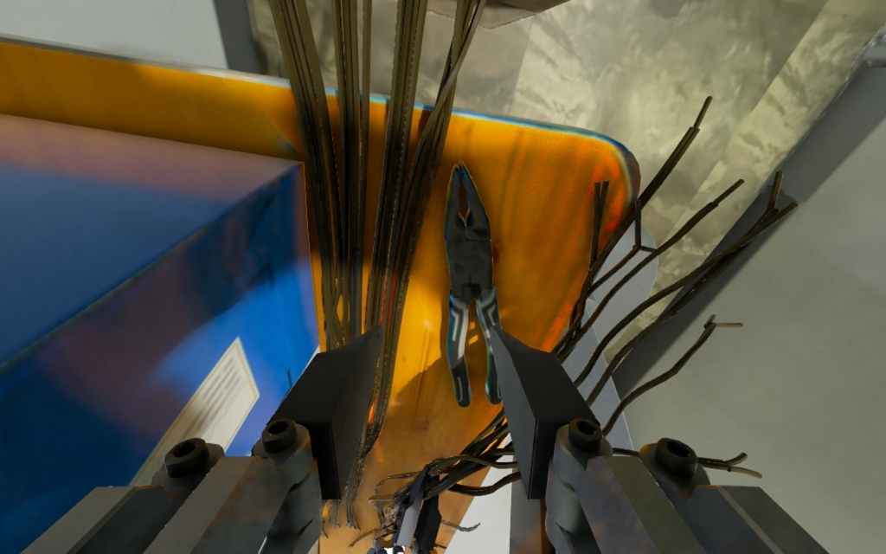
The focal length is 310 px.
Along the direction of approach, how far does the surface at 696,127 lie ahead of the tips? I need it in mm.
98 mm
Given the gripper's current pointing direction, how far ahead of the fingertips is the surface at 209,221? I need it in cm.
0.7 cm
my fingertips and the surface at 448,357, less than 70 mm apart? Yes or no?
No
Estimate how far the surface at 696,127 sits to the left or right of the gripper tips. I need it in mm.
Right: 158 mm
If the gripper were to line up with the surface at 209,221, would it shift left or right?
Left
